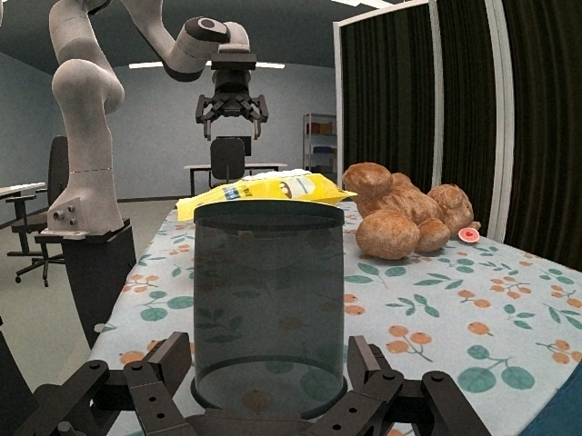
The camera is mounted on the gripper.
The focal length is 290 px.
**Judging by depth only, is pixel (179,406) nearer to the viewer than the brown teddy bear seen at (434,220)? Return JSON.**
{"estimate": true}

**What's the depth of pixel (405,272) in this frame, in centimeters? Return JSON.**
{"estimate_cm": 39.3}

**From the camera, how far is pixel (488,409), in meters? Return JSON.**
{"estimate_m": 0.137}

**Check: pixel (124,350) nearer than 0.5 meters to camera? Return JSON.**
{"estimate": true}

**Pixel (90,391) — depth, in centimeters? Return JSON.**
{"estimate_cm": 7.2}

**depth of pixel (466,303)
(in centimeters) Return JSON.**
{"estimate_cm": 29.0}

